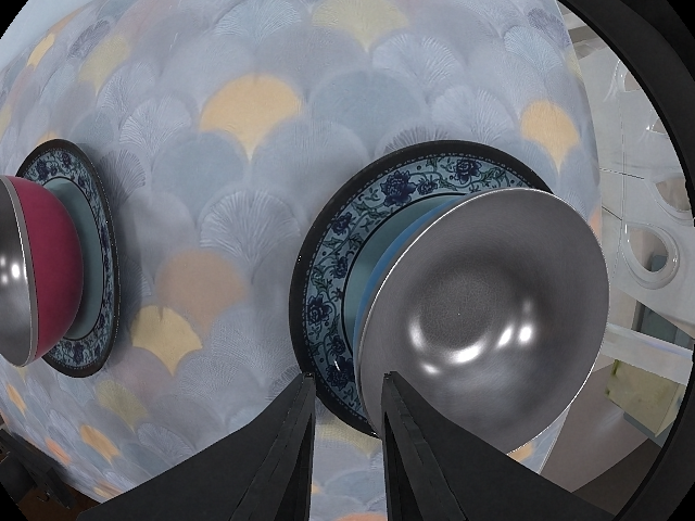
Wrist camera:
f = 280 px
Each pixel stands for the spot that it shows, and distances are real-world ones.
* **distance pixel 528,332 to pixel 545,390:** 4 centimetres.
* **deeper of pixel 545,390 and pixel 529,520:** Pixel 545,390.
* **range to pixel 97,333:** 14 centimetres.
